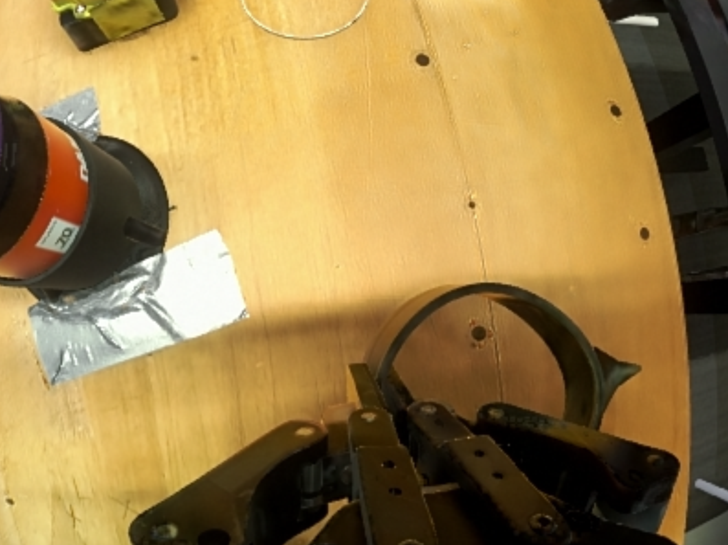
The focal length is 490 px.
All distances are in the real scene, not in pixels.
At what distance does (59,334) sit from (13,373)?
42 millimetres

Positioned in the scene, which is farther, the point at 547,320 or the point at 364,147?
the point at 364,147

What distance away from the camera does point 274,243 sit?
9.87 inches

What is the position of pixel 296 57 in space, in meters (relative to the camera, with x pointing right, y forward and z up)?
(-0.036, 0.261, 0.124)

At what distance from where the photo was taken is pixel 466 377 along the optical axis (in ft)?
0.838

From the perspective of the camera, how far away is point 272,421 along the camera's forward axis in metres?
0.243

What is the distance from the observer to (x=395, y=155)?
262 mm

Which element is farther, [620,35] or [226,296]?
[620,35]

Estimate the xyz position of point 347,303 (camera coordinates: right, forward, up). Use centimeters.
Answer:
(-0.9, 25.2, -1.6)

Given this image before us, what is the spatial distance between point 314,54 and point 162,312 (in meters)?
0.170

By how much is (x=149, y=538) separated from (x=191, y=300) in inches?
7.15

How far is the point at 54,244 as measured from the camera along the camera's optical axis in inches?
6.47

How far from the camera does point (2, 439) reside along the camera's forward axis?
0.223 m

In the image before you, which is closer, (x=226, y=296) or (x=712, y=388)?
(x=226, y=296)

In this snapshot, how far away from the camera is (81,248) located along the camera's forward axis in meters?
0.181

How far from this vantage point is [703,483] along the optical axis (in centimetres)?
114.7

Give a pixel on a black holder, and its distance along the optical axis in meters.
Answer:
[138,213], 0.230 meters

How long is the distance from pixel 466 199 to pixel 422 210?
2.6 centimetres
